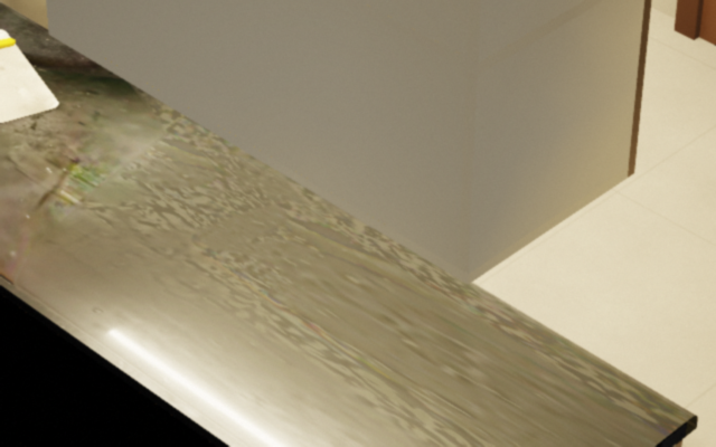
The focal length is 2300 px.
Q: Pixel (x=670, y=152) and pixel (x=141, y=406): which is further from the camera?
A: pixel (x=670, y=152)
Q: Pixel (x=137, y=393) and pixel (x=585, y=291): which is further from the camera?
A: pixel (x=585, y=291)
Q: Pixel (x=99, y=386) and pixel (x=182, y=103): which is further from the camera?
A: pixel (x=99, y=386)
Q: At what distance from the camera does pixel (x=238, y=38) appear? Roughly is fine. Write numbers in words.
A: three hundred thirteen centimetres
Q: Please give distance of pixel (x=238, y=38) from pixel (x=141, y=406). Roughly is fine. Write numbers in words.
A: eighty-nine centimetres
